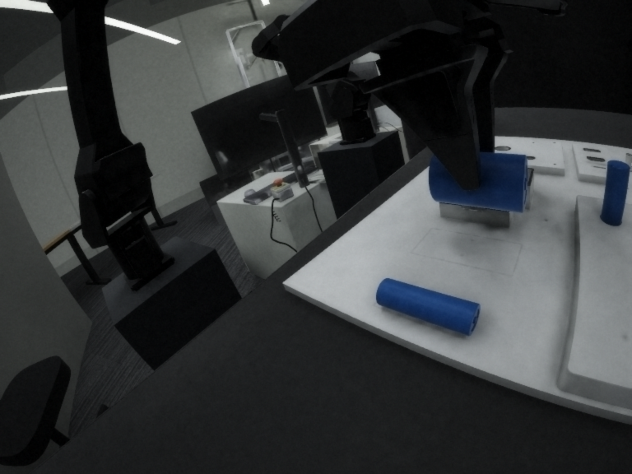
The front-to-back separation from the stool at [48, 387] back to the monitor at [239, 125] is seventy-three centimetres.
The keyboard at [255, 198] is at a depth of one hundred nineteen centimetres.
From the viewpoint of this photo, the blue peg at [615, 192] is nine centimetres away.
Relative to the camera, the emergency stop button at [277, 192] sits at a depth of one hundred eight centimetres.
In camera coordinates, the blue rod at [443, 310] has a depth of eleven centimetres.
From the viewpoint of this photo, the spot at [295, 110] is one hundred twenty-seven centimetres away.
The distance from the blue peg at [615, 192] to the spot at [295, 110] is one hundred thirty-six centimetres.
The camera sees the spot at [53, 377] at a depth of fifty-two centimetres.
